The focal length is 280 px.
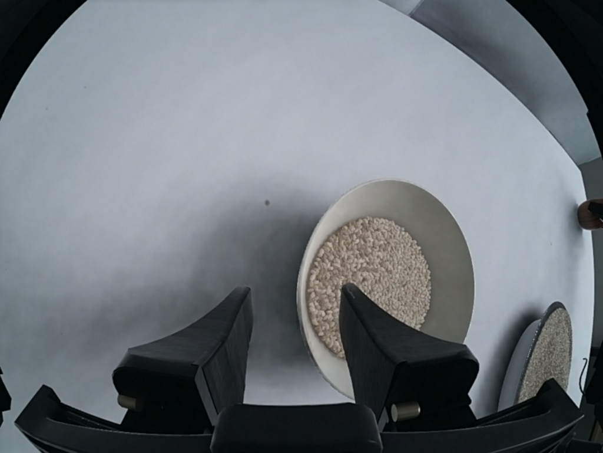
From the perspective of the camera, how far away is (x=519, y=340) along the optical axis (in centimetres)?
26.2

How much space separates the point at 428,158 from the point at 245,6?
23.3 centimetres

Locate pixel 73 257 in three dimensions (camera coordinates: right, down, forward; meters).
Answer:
(-0.140, 0.019, 0.130)

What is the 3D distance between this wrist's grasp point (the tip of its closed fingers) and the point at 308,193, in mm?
90

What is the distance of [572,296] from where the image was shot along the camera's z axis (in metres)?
0.364

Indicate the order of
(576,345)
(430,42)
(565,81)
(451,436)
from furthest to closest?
(576,345)
(565,81)
(430,42)
(451,436)

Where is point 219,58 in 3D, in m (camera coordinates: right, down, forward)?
(-0.065, -0.134, 0.188)

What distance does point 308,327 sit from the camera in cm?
14.2

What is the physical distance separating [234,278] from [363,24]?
30.2 centimetres

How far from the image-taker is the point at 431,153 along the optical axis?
24.8 centimetres

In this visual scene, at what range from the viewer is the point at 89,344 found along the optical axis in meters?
0.124

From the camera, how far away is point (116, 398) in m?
0.122

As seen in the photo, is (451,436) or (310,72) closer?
(451,436)

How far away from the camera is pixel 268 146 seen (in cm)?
18.8

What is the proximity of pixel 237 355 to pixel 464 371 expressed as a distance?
7.2 centimetres

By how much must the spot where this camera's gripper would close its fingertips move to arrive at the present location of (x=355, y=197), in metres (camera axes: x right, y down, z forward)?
(0.031, -0.051, 0.024)

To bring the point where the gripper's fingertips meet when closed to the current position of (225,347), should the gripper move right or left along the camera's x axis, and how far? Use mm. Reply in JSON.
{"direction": "left", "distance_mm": 20}

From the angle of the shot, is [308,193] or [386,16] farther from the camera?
[386,16]

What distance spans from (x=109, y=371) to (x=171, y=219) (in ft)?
0.342

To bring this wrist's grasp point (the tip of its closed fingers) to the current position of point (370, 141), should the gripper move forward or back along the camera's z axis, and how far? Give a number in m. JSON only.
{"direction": "forward", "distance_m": 0.097}

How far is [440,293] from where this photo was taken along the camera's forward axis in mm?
177

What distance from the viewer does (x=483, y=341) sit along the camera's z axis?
9.20 inches

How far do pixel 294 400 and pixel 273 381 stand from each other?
21 millimetres

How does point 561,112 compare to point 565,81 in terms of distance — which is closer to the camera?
point 565,81

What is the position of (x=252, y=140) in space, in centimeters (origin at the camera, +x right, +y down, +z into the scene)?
(-3.4, -6.0, 18.5)

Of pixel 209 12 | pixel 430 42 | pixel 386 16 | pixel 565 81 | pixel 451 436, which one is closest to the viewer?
pixel 451 436

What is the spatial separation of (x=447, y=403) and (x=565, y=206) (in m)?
0.632
